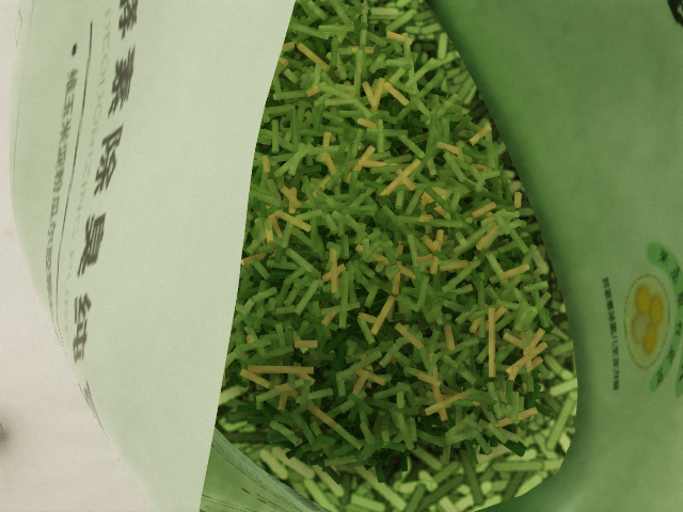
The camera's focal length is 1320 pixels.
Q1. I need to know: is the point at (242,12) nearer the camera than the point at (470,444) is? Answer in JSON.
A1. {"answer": true}

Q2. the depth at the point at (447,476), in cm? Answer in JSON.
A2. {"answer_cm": 30.8}

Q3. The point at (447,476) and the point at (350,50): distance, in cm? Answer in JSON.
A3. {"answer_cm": 10.6}

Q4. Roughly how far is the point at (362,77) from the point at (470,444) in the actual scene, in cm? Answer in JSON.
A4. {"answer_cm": 9.5}

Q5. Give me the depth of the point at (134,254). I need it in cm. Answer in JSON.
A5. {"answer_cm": 17.6}

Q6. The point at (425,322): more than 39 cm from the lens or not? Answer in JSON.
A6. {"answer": false}

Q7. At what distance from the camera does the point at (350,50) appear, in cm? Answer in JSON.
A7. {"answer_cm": 32.6}

